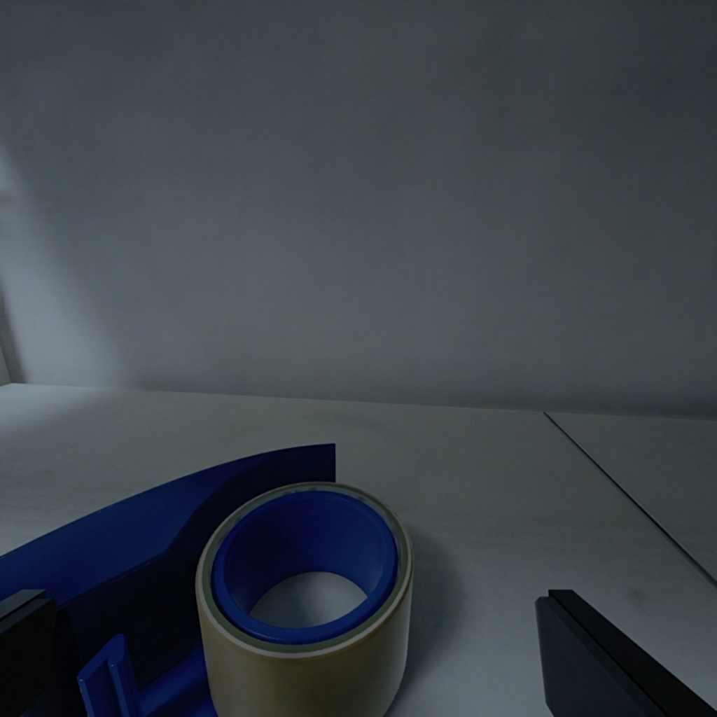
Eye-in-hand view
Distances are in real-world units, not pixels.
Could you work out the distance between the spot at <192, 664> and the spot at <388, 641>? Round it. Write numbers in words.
Three inches
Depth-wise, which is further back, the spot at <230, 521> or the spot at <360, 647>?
The spot at <230, 521>
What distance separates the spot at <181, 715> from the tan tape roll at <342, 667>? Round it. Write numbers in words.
Three inches
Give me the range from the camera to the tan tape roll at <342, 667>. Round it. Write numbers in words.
Four inches
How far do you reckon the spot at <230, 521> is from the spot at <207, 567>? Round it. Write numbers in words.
One inch
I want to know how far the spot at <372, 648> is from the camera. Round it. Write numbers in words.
Four inches
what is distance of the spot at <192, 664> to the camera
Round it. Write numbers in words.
Five inches
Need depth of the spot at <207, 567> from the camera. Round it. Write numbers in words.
Five inches
